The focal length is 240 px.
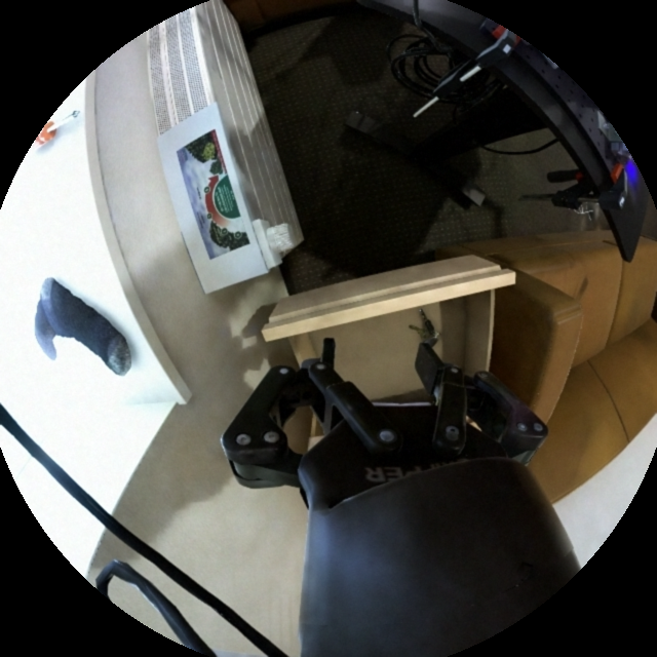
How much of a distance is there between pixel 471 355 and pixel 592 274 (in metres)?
0.66

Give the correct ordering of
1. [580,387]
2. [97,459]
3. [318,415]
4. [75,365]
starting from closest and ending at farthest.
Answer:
[318,415] < [97,459] < [75,365] < [580,387]

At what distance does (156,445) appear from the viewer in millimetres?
200

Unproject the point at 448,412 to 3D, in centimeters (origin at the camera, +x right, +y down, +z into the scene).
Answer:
(4.7, 3.3, 8.4)

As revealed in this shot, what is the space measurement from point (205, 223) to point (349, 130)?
2.445ft

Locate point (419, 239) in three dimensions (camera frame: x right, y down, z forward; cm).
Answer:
(36.8, -36.0, 88.3)

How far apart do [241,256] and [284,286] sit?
52.0 centimetres

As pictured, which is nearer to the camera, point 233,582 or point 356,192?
point 233,582

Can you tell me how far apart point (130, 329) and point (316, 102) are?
98.1cm

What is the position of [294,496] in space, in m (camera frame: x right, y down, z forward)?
(-0.085, 0.415, 0.490)

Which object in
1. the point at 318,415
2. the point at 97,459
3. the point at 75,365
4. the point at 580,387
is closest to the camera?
the point at 318,415

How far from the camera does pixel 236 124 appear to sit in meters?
0.30

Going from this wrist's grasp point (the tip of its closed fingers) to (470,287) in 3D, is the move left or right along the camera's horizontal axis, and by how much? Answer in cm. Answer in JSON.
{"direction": "right", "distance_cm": 16.2}

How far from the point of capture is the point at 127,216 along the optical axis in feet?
0.68

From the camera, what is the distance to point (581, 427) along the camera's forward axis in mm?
461

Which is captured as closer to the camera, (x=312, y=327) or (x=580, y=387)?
(x=312, y=327)

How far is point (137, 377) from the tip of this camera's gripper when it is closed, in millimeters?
301

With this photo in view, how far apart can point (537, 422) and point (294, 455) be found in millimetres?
109

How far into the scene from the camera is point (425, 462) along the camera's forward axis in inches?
2.70

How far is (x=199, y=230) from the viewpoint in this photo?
318 millimetres

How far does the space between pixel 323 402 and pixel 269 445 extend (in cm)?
5.7

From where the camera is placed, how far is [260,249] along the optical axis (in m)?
0.34

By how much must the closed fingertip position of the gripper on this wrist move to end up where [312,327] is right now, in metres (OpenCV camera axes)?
(-0.056, -0.016, 0.152)

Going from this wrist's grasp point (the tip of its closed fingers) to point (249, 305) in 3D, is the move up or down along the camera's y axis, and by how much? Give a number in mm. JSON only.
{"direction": "up", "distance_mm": 69}

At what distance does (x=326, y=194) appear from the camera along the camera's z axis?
814 mm

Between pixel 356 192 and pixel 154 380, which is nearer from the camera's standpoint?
pixel 154 380

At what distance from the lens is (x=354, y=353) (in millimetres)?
474
